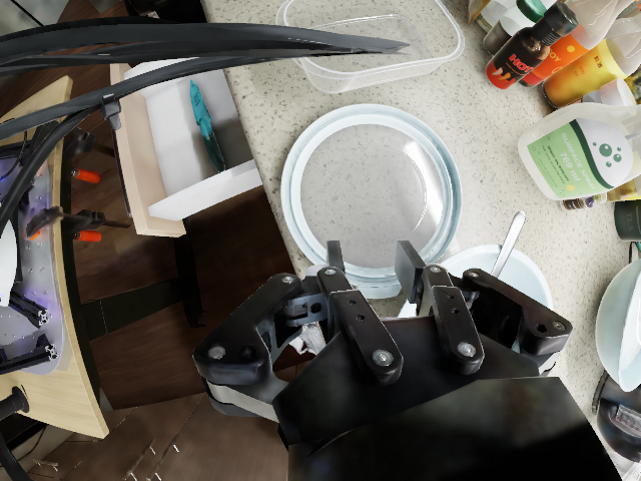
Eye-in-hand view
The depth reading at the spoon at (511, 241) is 20.3 cm.
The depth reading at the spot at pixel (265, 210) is 113.9 cm.
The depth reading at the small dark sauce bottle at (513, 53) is 23.1 cm.
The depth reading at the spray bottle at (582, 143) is 19.3 cm.
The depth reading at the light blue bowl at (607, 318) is 25.1 cm.
